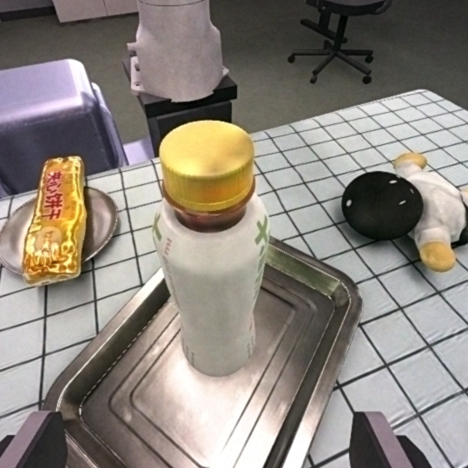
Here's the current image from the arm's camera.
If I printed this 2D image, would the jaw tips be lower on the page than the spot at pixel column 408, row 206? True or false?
True.

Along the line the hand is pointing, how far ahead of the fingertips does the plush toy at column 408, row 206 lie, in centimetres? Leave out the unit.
22.1

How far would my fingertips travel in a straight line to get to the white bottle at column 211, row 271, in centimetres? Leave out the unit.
5.5

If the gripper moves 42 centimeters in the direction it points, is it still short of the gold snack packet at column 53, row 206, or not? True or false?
False.

